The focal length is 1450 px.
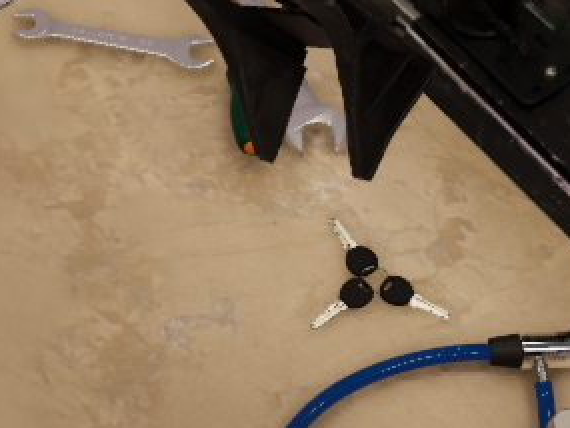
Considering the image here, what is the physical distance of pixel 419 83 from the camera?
85.2 centimetres

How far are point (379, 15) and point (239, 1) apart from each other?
0.414m

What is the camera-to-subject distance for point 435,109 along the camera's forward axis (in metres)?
1.151

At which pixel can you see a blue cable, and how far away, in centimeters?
[521, 355], 99.9 centimeters

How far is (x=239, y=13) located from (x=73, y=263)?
0.273 m

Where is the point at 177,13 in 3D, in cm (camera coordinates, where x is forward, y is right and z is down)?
(120.7, -9.0, -16.8)

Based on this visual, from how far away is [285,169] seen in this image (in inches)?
43.91

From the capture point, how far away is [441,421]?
0.995m

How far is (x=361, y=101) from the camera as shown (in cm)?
83.9

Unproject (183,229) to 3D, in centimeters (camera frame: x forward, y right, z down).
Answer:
(108.3, -7.6, 1.1)

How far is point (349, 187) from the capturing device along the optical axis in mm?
1106

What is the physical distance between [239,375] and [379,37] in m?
0.294

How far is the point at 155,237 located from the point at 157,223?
13 millimetres

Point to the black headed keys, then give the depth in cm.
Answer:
[405, 297], 104.3 cm

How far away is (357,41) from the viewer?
0.808 metres

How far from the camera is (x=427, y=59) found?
84.2cm
